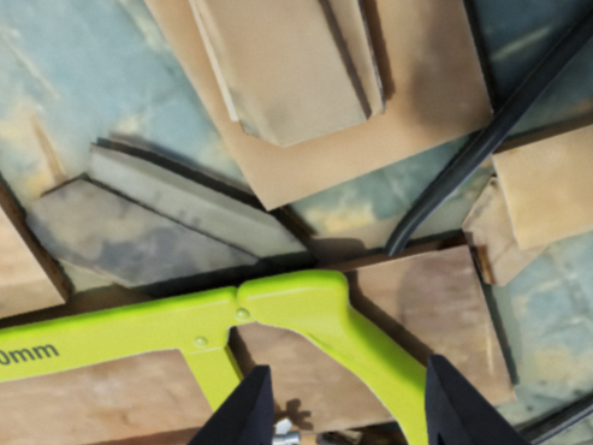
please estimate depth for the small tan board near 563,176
The z-distance from the camera to the small tan board near 563,176 is 0.204 m.

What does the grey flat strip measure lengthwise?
The object referred to as the grey flat strip is roughly 0.099 m long.

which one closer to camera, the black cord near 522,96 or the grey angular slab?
Of the black cord near 522,96 and the grey angular slab, the lower depth value goes to the black cord.

